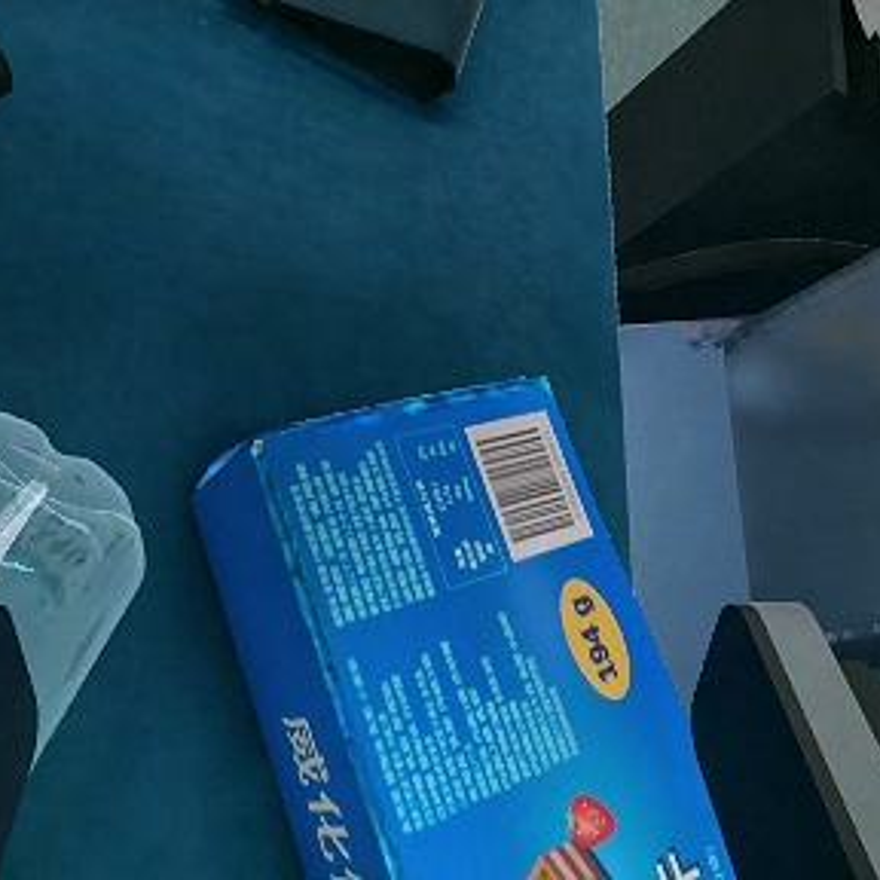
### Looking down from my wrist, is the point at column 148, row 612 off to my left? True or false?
true

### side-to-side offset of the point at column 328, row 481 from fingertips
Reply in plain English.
Measured left/right from the fingertips, the point at column 328, row 481 sits 0.7 cm to the left.

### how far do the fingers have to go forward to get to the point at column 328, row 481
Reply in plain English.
Looking down the gripper's axis, the fingertips are behind the point at column 328, row 481 by 11.2 cm.

